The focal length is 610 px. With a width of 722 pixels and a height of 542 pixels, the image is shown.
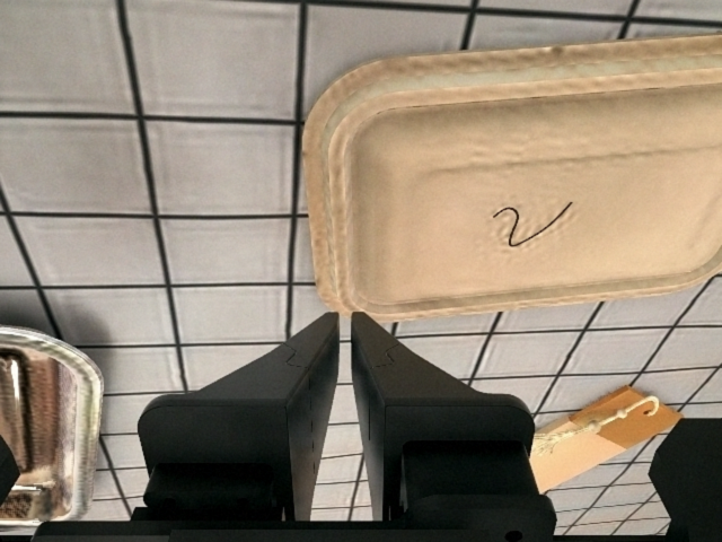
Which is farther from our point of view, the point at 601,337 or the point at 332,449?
the point at 332,449

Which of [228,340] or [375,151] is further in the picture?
[228,340]

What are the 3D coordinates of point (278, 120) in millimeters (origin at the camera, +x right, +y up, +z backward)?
(-26, 47, -191)

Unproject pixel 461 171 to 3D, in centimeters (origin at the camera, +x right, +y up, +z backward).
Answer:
(3.3, 3.3, -20.1)

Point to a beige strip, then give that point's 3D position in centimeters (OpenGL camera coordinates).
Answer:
[617, 419], at (15.1, -8.7, -35.9)

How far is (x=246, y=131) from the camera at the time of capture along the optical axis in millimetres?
192

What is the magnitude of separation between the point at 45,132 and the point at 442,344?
0.188 m

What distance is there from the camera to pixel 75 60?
170 millimetres

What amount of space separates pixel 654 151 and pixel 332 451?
23.8 centimetres

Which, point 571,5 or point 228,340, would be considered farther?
point 228,340

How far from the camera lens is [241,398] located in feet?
0.382

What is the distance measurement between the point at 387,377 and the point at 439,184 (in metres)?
0.095

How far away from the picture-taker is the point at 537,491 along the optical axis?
10.8 cm

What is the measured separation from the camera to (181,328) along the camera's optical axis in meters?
0.259

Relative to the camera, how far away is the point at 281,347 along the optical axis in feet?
0.488

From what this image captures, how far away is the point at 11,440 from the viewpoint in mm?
301

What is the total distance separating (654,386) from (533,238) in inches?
6.80

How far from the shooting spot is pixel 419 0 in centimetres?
16.9

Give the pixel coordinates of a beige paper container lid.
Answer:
(522, 204)
